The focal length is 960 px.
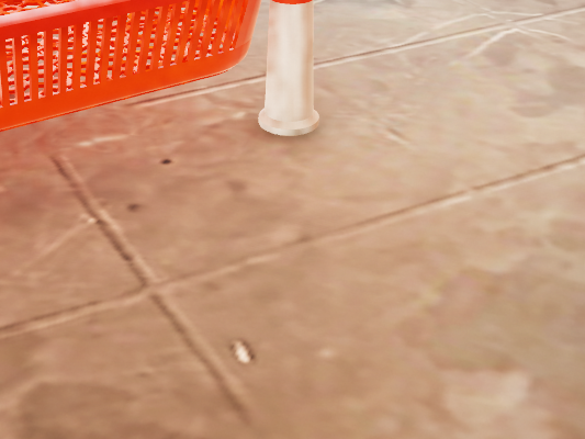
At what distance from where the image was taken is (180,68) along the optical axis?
0.485 metres

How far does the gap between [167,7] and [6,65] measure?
0.082m

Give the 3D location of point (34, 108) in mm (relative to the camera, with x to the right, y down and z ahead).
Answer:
(-121, -52, 447)

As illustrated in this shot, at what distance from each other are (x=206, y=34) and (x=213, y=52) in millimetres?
13

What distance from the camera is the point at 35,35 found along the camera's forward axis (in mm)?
421

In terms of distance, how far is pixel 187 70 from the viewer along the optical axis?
1.604 ft

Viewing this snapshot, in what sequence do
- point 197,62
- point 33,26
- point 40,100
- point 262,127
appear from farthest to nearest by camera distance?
point 262,127 > point 197,62 > point 40,100 > point 33,26

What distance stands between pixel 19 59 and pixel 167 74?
0.083 meters

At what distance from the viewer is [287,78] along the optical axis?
0.504 m

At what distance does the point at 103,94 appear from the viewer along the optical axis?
18.37 inches

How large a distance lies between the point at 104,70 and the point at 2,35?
0.067 metres

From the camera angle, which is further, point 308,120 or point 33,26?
point 308,120

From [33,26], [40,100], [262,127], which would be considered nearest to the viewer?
[33,26]

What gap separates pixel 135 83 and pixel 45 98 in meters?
0.048

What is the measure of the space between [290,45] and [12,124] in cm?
14.6

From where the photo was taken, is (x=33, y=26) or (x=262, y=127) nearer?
(x=33, y=26)

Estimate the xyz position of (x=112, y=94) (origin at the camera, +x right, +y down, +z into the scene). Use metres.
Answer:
(-0.088, -0.061, 0.470)

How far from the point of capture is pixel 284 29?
0.491 m

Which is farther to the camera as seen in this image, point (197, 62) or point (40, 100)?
point (197, 62)

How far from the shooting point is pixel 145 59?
46.8 cm

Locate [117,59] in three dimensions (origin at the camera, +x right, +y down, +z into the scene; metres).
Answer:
(-0.083, -0.076, 0.458)

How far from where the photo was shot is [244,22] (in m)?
0.493

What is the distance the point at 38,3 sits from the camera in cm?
59.0
